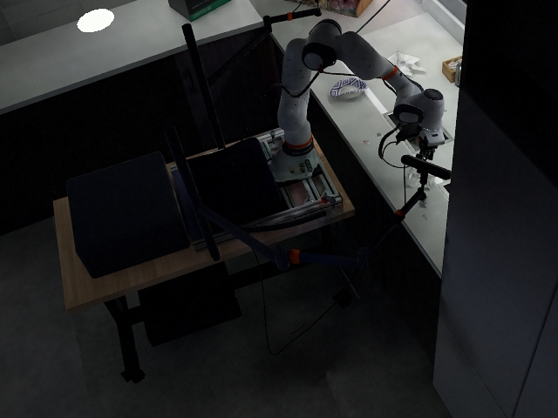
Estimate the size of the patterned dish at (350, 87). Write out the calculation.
Physical size ≈ 17.0 cm
Edge pixels: (330, 94), (365, 82)
Size in the image = √((365 - 330)² + (94 - 82)²) = 37 px
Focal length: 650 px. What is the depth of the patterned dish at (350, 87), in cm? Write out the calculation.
Distance from the camera = focal length · physical size / size in the image = 650 · 17.0 / 37 = 298.6 cm
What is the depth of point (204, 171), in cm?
272.6
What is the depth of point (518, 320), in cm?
178.9
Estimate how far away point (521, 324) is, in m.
1.776
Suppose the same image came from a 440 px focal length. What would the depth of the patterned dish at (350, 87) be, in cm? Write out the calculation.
Distance from the camera = focal length · physical size / size in the image = 440 · 17.0 / 37 = 202.2 cm
